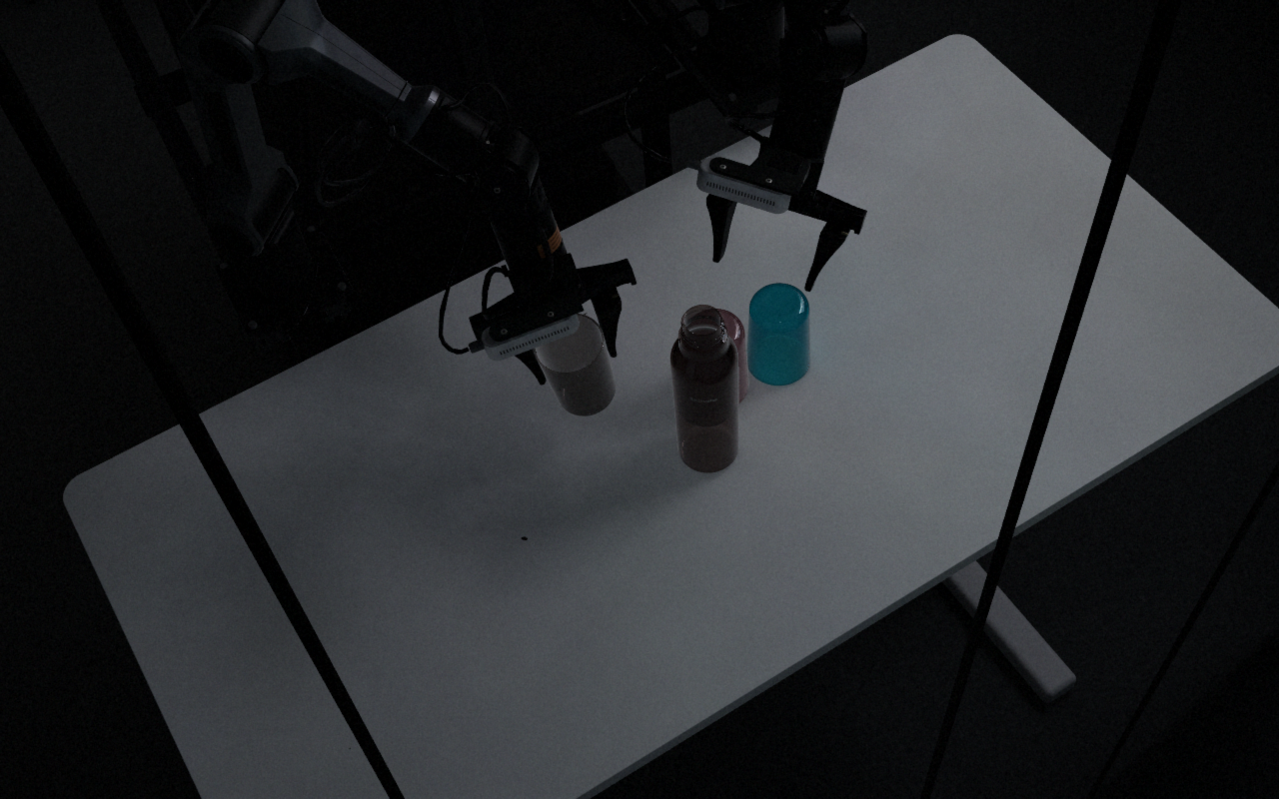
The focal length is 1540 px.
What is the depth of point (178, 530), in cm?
159.7
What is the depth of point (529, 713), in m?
1.458
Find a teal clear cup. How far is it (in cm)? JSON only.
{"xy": [787, 309], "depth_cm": 158.3}
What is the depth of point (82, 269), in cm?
280.6
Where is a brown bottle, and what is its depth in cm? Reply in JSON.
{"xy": [698, 428], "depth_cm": 152.2}
